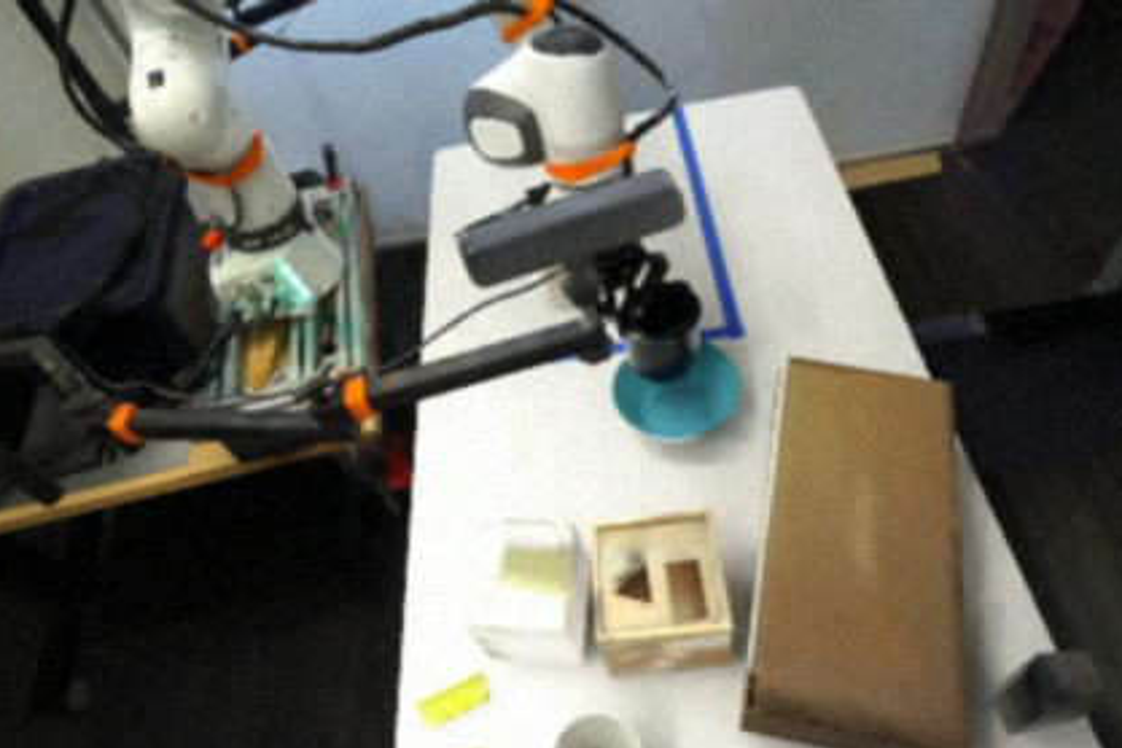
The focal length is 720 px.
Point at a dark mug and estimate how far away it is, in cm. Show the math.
Position in the image: (657, 340)
Edges: (627, 337), (699, 325)
Size in pixels = sqrt((699 - 627)^2 + (337 - 325)^2) = 73 px
True size: about 9.0 cm
Distance = focal length * true size / size in pixels = 720 * 9.0 / 73 = 88.8 cm
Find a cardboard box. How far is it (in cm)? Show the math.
Position in the image: (854, 531)
Edges: (759, 553), (963, 574)
Size in pixels = sqrt((963 - 759)^2 + (574 - 553)^2) = 205 px
True size: about 20.6 cm
Distance = focal length * true size / size in pixels = 720 * 20.6 / 205 = 72.4 cm
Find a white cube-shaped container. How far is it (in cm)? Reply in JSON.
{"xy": [542, 614], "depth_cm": 77.0}
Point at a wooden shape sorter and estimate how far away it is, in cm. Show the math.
Position in the image: (692, 644)
Edges: (653, 514), (667, 672)
Size in pixels = sqrt((667 - 653)^2 + (672 - 514)^2) = 159 px
True size: about 18.4 cm
Distance = focal length * true size / size in pixels = 720 * 18.4 / 159 = 83.3 cm
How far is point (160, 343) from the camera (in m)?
1.049
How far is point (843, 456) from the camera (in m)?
0.814
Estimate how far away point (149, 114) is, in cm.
81.3
